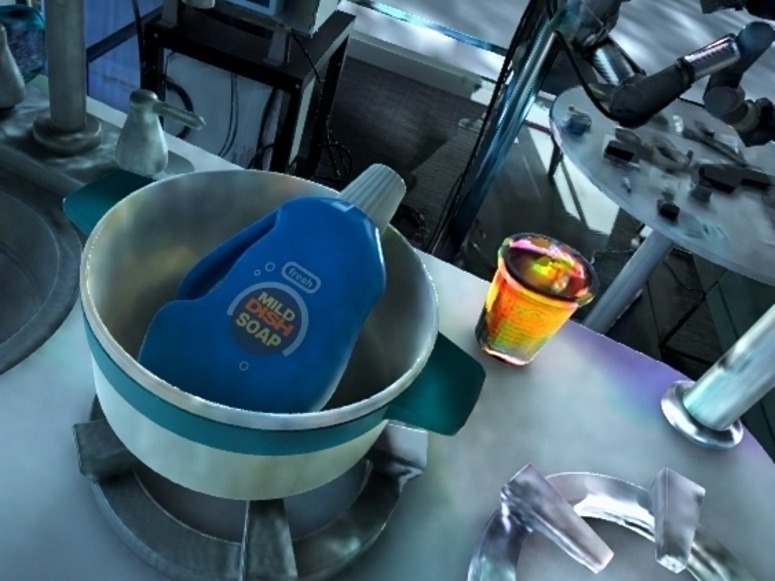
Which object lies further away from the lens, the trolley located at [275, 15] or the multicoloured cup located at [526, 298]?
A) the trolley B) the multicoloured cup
A) the trolley
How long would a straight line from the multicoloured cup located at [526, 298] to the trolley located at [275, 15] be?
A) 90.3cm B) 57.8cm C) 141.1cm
C) 141.1cm
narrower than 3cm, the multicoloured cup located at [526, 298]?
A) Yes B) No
B) No
